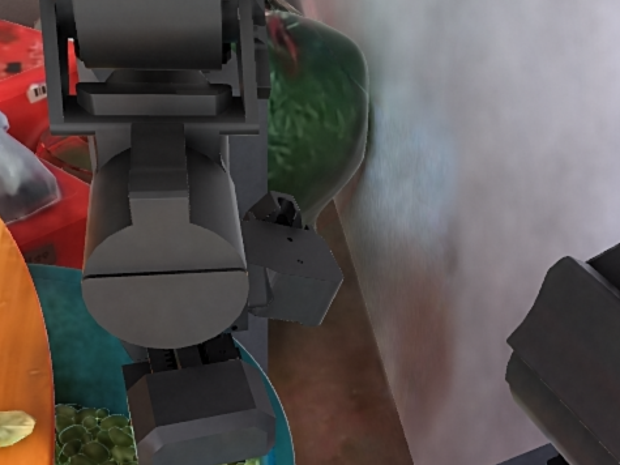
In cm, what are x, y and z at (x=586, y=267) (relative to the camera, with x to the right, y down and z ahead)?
(9.4, 1.1, 26.7)

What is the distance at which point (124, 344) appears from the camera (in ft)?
1.492

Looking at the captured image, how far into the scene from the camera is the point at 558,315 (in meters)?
0.271

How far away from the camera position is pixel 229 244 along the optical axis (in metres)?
0.295

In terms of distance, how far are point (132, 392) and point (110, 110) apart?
13.2 cm

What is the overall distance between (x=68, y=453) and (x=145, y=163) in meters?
0.359

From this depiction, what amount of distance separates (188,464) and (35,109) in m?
1.254

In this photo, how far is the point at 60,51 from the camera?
1.077ft

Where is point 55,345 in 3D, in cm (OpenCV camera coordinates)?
(-18.9, 8.7, 64.0)

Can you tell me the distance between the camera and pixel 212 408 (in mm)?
366

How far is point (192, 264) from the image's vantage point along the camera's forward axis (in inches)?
11.73

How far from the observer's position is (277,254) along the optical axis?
42.5cm

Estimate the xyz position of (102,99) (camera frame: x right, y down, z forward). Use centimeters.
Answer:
(-7.5, -4.8, 32.1)

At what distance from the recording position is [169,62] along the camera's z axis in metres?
0.338

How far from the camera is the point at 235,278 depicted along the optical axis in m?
0.302

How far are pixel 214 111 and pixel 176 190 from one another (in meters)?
0.057
